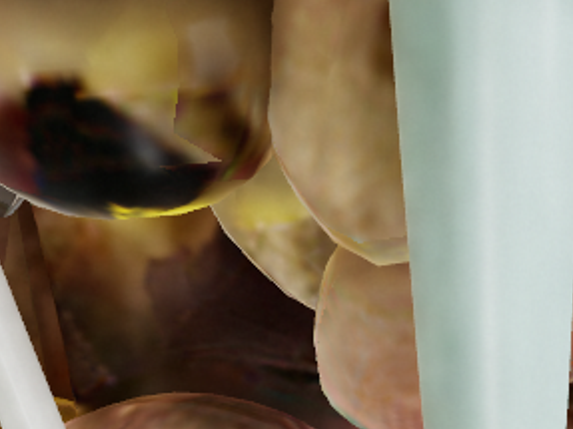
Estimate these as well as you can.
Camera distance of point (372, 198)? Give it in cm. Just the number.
15.3

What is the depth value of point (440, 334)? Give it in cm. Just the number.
13.3

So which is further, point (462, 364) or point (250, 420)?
point (250, 420)

